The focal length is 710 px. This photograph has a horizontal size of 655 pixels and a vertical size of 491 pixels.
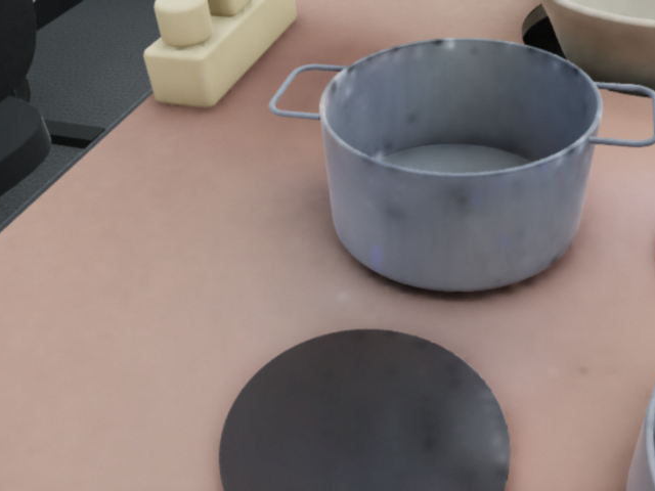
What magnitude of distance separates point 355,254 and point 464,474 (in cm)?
11.1

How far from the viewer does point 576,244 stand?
316mm

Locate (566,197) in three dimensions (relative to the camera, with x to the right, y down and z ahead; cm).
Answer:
(9.3, -1.9, 27.6)

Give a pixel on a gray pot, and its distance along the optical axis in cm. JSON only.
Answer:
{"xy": [474, 162], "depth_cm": 36.0}

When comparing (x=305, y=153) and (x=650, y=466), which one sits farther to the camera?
(x=305, y=153)

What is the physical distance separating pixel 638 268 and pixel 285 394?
15.9 centimetres

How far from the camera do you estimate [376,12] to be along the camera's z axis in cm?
53.0

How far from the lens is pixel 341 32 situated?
0.509 meters

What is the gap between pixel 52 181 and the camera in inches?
18.44

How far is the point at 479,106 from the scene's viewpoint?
1.172 feet

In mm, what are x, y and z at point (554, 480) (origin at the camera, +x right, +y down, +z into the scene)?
(74, 76, 230)

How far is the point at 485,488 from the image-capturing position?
0.226 meters

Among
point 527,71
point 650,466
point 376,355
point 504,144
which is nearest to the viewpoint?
point 650,466

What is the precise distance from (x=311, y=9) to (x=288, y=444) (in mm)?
390

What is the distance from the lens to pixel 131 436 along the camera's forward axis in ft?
0.847

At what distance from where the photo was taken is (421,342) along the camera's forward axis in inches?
10.82

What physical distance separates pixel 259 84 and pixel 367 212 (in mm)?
205

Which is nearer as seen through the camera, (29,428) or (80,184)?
(29,428)
